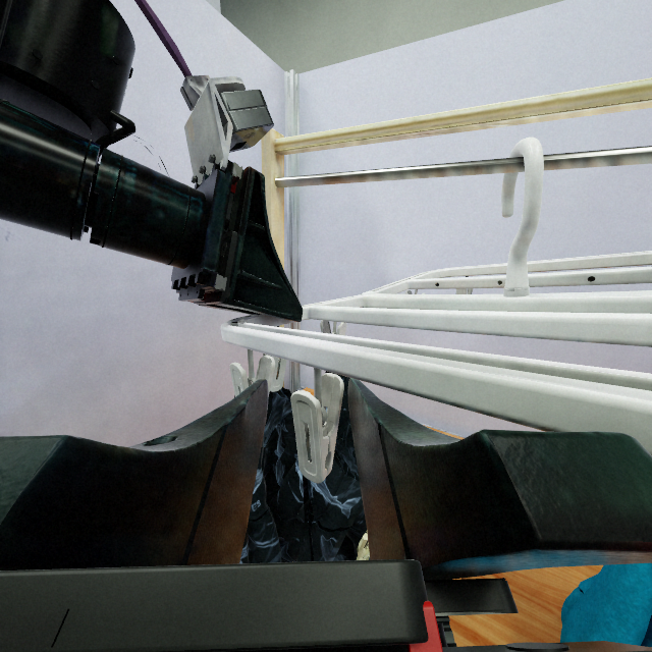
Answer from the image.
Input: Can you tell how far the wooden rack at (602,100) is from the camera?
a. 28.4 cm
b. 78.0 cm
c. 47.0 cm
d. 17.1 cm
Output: d. 17.1 cm
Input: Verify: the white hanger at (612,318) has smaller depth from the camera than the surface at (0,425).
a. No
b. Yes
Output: b. Yes
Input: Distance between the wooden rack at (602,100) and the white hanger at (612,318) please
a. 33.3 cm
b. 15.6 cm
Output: b. 15.6 cm
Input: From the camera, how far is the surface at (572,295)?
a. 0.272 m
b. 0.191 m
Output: b. 0.191 m
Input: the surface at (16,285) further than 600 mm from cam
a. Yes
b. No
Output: b. No
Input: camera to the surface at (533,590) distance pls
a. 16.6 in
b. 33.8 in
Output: a. 16.6 in
